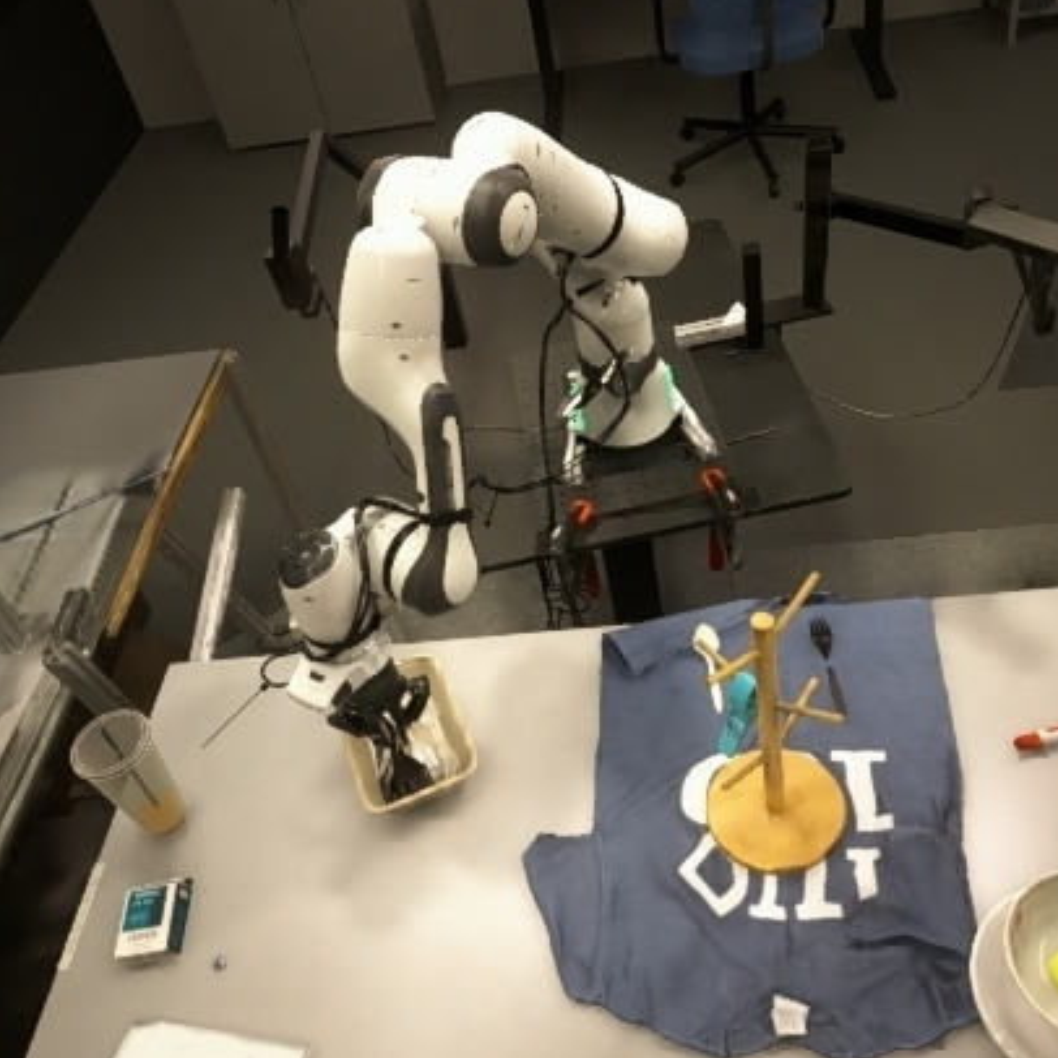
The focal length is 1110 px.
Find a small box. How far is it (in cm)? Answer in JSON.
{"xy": [162, 918], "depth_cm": 132.0}
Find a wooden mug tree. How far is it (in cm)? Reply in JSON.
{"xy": [772, 835], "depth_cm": 128.7}
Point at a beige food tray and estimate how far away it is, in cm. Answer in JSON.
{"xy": [465, 746], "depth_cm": 141.2}
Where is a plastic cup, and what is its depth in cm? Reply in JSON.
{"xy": [147, 803], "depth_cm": 136.9}
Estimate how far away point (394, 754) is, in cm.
143.1
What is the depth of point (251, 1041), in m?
1.212
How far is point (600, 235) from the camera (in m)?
1.408
